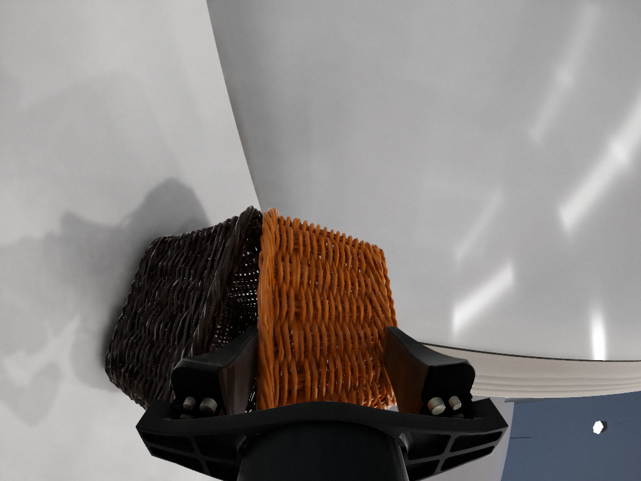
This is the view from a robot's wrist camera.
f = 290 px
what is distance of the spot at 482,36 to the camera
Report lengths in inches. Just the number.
7.2
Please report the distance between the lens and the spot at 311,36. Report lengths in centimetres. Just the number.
23.2
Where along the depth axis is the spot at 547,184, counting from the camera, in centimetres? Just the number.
28.8
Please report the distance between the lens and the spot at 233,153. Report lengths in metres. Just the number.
0.343
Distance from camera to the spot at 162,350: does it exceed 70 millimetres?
Yes
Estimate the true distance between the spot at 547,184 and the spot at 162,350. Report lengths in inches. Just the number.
17.7
